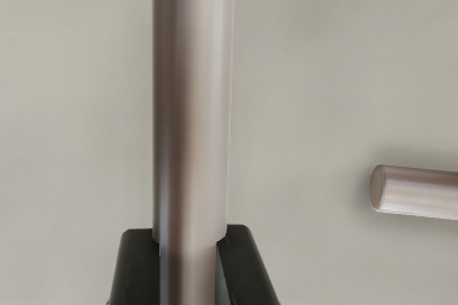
**Question:** Is the shaft located at (388,180) less than 3 centimeters from where the fingers end?
**Answer:** No

